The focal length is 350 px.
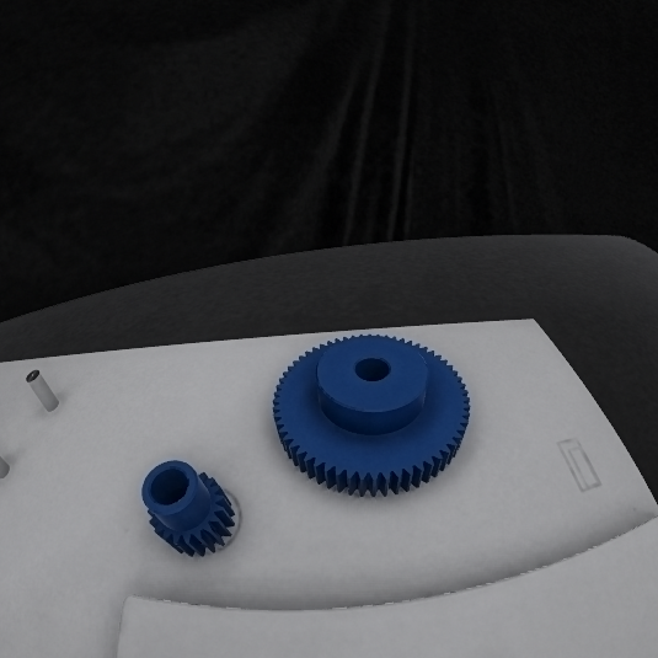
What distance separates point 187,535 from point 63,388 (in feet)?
0.37

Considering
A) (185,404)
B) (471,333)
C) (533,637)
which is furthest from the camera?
(471,333)

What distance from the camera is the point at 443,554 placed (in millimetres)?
72

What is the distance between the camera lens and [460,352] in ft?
0.45

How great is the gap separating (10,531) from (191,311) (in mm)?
148

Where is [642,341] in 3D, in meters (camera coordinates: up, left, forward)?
(-0.004, -0.180, 0.143)

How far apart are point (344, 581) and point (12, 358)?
245 millimetres

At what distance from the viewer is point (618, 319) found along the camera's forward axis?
0.16m

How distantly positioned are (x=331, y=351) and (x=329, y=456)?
0.111ft

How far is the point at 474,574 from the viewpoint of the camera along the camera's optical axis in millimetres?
66

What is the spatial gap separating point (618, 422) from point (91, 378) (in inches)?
9.13

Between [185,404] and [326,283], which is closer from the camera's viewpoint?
[185,404]

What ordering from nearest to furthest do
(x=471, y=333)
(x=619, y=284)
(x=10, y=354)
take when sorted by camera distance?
(x=471, y=333) < (x=10, y=354) < (x=619, y=284)

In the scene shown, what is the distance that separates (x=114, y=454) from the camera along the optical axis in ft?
0.34

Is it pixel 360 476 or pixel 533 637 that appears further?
pixel 360 476

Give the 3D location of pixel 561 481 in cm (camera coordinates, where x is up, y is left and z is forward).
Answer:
(-4.6, -7.1, 8.2)

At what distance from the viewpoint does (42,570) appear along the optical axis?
0.06 metres

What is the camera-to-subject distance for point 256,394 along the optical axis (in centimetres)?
12.4

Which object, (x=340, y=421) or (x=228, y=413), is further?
(x=228, y=413)

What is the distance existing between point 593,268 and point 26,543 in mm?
365

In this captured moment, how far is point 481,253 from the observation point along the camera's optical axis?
0.24 m

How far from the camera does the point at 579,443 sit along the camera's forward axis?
9.2 cm

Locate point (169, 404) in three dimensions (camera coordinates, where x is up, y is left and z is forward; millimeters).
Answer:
(-28, 61, 122)
